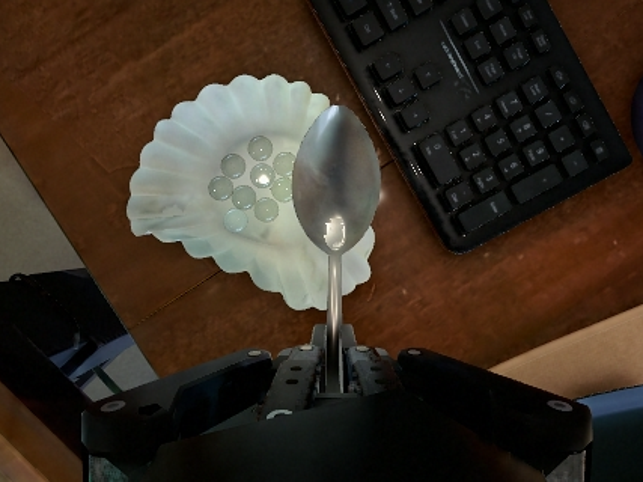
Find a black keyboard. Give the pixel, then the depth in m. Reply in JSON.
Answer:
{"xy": [497, 136], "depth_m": 0.249}

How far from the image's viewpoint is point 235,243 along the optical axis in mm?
259

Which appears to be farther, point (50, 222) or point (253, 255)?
point (50, 222)

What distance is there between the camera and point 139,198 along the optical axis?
0.768ft

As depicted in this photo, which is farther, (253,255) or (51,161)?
(51,161)

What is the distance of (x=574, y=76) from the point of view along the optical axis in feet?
0.804

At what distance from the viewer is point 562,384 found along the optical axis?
26.7 centimetres

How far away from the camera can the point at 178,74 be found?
274 millimetres

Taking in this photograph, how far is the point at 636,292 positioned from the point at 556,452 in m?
0.261

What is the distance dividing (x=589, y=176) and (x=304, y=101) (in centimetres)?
20.2

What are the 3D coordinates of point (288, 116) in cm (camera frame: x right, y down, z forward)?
(-2.3, -8.7, 25.6)

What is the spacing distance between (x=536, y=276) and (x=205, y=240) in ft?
0.798

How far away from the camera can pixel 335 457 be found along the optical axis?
39mm

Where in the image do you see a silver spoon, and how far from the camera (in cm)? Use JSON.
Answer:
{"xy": [341, 176], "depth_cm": 17.9}

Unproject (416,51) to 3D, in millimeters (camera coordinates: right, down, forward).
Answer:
(67, -132, 254)

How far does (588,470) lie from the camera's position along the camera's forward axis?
0.091 m

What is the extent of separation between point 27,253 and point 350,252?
115.9cm

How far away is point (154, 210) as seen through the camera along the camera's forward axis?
24.5cm
